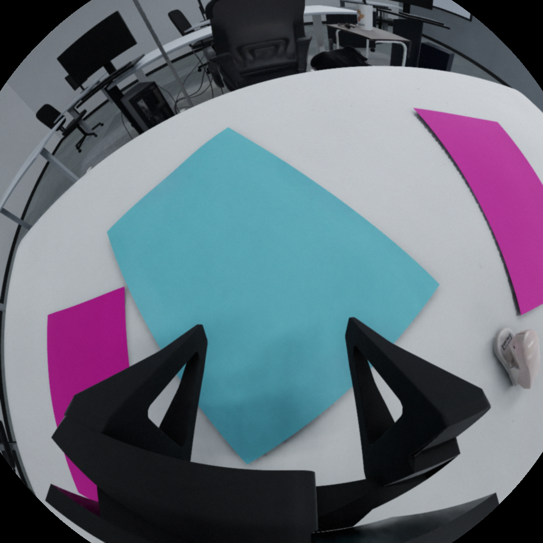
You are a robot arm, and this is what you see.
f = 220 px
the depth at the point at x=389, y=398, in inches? 5.3 in
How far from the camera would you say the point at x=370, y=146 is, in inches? 8.4 in
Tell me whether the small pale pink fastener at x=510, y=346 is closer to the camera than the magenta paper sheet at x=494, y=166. yes
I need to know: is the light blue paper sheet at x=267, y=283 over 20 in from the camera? no
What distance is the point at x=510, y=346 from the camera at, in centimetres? 10.3 cm
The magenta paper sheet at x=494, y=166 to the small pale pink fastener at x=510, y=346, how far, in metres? 0.241 m
